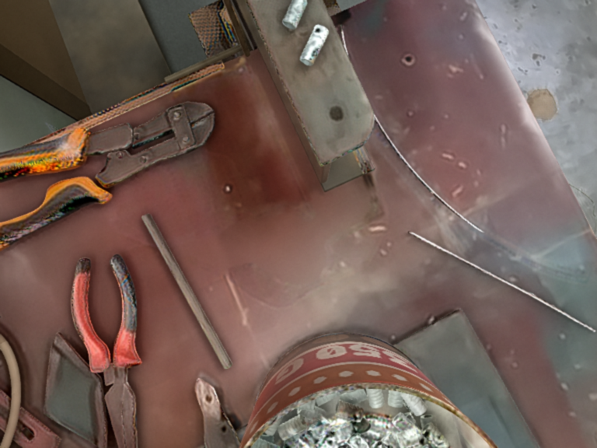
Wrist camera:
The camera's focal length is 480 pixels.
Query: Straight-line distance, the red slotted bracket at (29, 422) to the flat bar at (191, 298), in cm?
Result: 16.3 cm
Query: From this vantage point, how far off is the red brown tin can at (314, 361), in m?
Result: 0.300 m
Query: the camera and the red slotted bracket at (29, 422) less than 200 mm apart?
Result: no
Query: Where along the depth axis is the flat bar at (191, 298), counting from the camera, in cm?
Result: 38.6 cm
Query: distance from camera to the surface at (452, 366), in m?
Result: 0.380 m
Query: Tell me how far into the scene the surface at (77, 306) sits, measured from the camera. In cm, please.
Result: 38.0 cm
